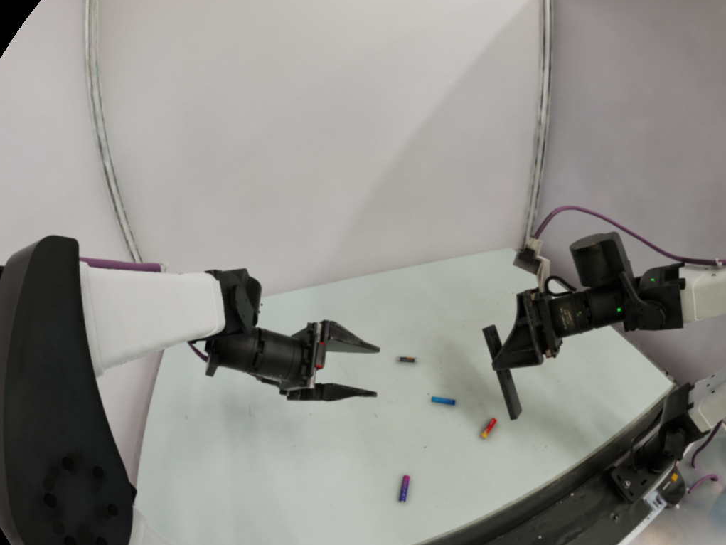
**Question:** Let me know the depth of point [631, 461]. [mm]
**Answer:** 289 mm

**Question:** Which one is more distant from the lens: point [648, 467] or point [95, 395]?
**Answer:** Point [648, 467]

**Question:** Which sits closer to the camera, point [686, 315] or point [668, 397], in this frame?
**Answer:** Point [686, 315]

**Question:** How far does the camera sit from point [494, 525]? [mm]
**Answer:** 327 mm

